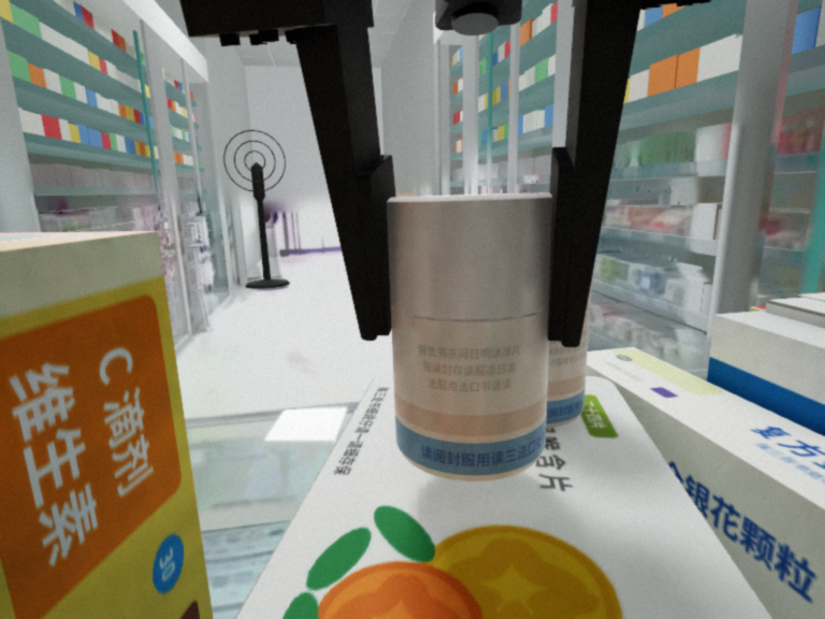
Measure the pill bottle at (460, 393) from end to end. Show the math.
Physical span: about 3.7 cm
Edges: (394, 393), (546, 394)
Apparent span = sqrt((546 - 394)^2 + (394 - 393)^2) = 152 px
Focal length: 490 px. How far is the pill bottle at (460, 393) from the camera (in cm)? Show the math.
Depth = focal length * physical span / apparent span = 490 * 3.7 / 152 = 11.9 cm
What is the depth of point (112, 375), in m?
0.090
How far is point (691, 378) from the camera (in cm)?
21.5
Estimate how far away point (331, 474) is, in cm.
14.8
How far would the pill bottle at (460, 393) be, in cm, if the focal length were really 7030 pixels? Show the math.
Depth = focal length * physical span / apparent span = 7030 * 3.7 / 152 = 171.1 cm
